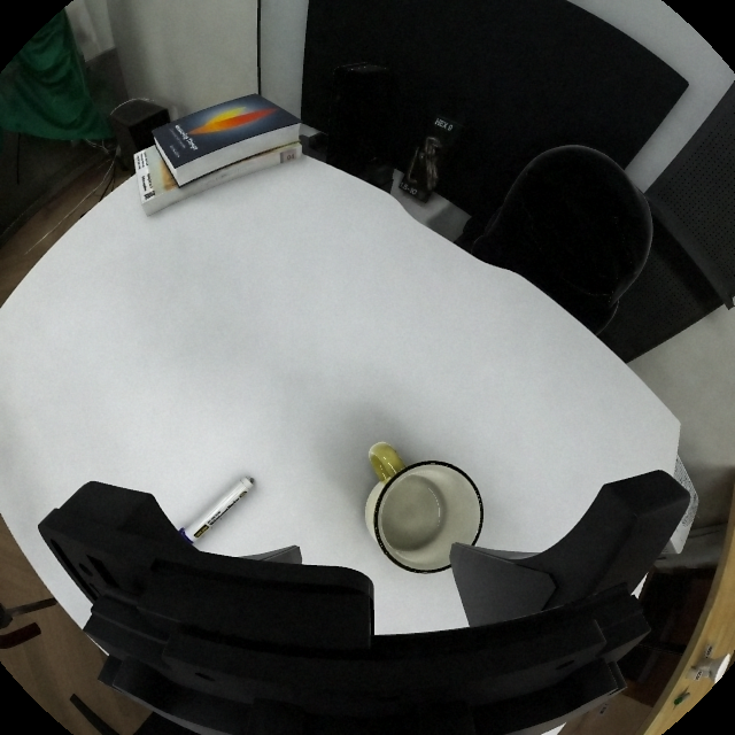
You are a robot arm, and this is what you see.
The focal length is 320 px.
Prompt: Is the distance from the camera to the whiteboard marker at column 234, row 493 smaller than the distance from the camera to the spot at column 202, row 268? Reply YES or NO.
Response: YES

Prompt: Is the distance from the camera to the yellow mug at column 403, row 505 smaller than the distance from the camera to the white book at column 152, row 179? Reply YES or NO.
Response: YES

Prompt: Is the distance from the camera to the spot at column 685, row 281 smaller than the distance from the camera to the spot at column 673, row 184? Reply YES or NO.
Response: NO

